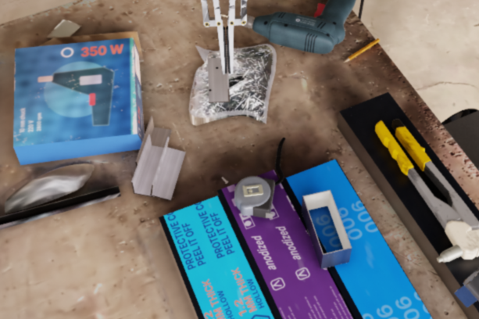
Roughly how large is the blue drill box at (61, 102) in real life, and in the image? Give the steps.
Actual size ≈ 20.5 cm
Edge pixels: (14, 107), (141, 95)
Apparent size = √((141 − 14)² + (107 − 95)²) = 128 px
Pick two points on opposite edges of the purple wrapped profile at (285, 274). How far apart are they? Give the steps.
Actual size ≈ 9.0 cm
Edge pixels: (261, 287), (317, 258)
Apparent size = √((317 − 261)² + (287 − 258)²) = 63 px
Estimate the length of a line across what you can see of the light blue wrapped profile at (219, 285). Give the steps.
Actual size ≈ 10.0 cm
Edge pixels: (187, 300), (253, 270)
Apparent size = √((253 − 187)² + (300 − 270)²) = 72 px
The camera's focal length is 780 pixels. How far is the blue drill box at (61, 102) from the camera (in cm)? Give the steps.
Distance from the camera = focal length × actual size ÷ apparent size = 780 × 20.5 ÷ 128 = 124.9 cm
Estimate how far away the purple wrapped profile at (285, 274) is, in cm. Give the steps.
Distance from the camera = focal length × actual size ÷ apparent size = 780 × 9.0 ÷ 63 = 111.4 cm
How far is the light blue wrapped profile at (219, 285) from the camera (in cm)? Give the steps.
Distance from the camera = focal length × actual size ÷ apparent size = 780 × 10.0 ÷ 72 = 108.3 cm
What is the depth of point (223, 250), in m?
1.117
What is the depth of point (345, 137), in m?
1.297
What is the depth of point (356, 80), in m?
1.387
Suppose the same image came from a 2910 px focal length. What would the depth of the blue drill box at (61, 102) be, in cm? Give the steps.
Distance from the camera = focal length × actual size ÷ apparent size = 2910 × 20.5 ÷ 128 = 466.1 cm
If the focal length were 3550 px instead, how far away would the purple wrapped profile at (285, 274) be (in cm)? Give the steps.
Distance from the camera = focal length × actual size ÷ apparent size = 3550 × 9.0 ÷ 63 = 507.1 cm
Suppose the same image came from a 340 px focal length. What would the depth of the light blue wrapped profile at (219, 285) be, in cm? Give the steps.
Distance from the camera = focal length × actual size ÷ apparent size = 340 × 10.0 ÷ 72 = 47.2 cm
